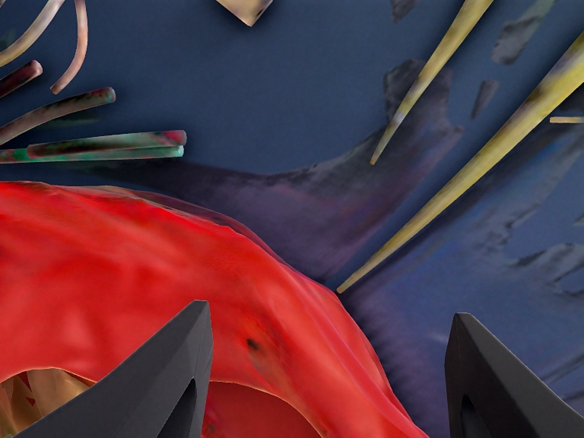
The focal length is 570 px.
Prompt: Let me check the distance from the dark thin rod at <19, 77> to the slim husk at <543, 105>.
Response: approximately 0.218 m

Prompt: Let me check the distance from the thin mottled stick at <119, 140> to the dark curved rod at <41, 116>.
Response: approximately 0.042 m

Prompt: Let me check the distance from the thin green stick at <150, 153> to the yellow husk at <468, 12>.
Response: approximately 0.139 m

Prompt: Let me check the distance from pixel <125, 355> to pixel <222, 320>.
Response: approximately 0.034 m

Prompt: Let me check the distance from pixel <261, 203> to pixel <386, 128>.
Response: approximately 0.062 m

